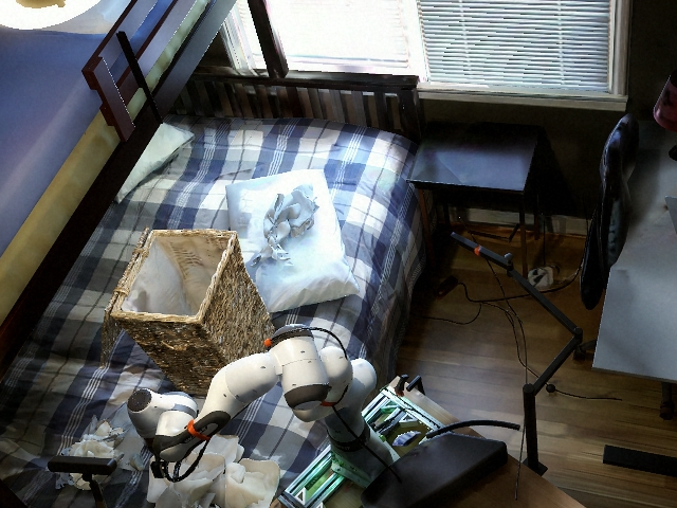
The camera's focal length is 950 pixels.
please estimate depth for the black cord located at (514, 428)
Measure in feet. No need to be exact. Don't use digits.
nine feet

In this photo, does the spot at (161, 6) lie less than 14 feet from the point the shot was taken from? Return a boolean.
true

Check if the spot at (185, 133) is closer to camera than the wicker laundry basket located at (229, 322). Return a boolean.
false

How far does the camera sit from the light grey cloth located at (277, 221)? Measure in feet. No need to be exact. Don't use digits.
eleven feet

the spot at (69, 37) further than 4.6 feet from cam
Return a boolean.
true

Camera-wise, the spot at (608, 386) or the spot at (68, 257), which is closer?
the spot at (68, 257)

